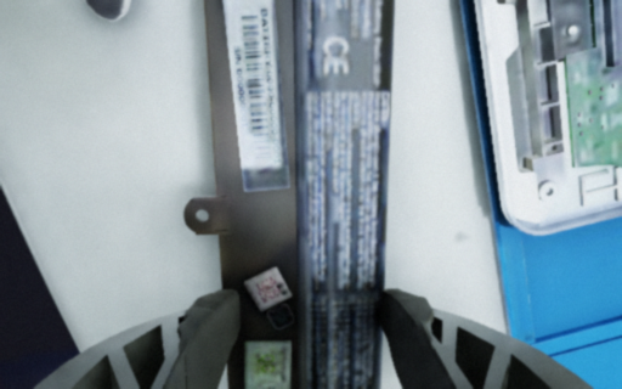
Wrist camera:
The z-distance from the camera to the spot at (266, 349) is 12 cm.
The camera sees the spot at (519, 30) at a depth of 12 cm.
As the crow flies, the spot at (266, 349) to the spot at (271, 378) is 1 cm.
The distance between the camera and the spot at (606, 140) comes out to 12 cm.
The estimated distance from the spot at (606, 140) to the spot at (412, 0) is 6 cm.
